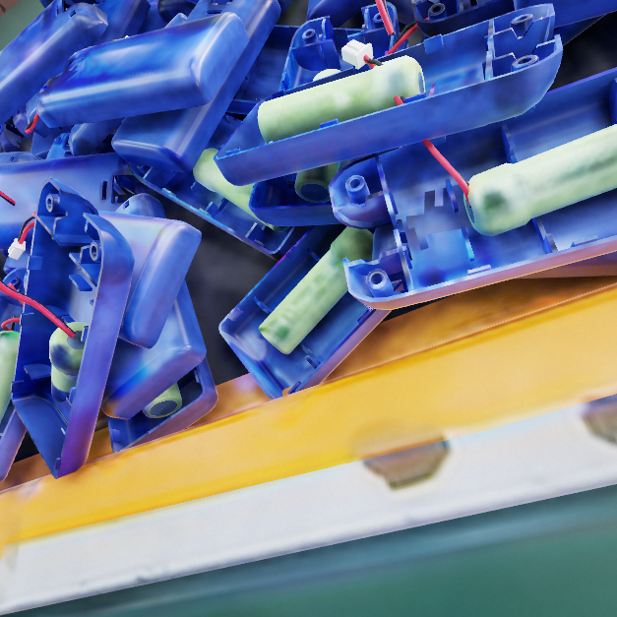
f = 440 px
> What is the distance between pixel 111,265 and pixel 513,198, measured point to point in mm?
100
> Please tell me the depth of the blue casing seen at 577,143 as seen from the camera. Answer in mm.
100
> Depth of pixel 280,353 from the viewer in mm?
155
